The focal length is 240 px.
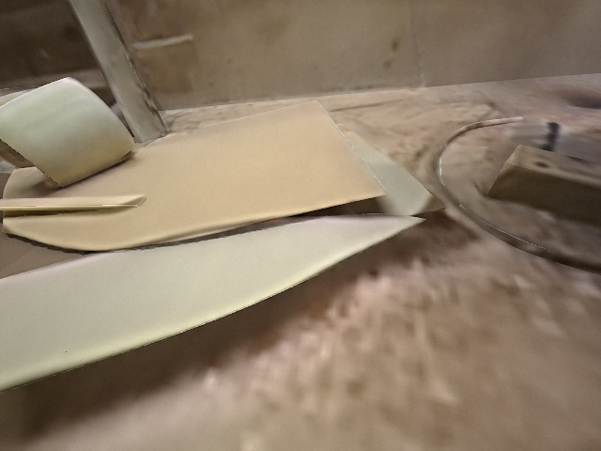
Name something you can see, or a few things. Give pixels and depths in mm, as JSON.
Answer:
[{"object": "flat tan sheet", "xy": [201, 165], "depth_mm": 359}, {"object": "pale cup", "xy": [72, 135], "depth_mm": 354}, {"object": "pale wooden stick", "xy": [44, 203], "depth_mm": 310}]

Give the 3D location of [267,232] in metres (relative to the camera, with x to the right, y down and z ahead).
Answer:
(-0.033, 0.007, 0.234)

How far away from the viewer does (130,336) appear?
0.148 m

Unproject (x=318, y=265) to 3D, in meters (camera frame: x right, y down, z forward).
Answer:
(0.014, 0.030, 0.182)

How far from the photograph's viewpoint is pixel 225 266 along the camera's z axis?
199 millimetres

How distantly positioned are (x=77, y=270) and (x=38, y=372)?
0.117m

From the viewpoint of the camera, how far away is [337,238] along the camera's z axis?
207 mm

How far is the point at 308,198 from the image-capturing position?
250 mm

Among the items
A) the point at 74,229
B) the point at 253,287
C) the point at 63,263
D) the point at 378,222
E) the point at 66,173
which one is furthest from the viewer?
the point at 66,173

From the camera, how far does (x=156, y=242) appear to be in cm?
23.8

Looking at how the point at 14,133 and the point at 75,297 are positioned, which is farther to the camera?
the point at 14,133

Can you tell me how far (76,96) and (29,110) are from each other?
0.059 meters

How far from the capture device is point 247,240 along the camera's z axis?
0.749 ft

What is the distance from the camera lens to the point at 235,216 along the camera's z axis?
248mm

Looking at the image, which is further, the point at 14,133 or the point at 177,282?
the point at 14,133

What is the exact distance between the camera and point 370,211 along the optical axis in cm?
25.3

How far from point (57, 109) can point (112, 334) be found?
38.0 cm

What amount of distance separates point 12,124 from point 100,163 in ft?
0.327
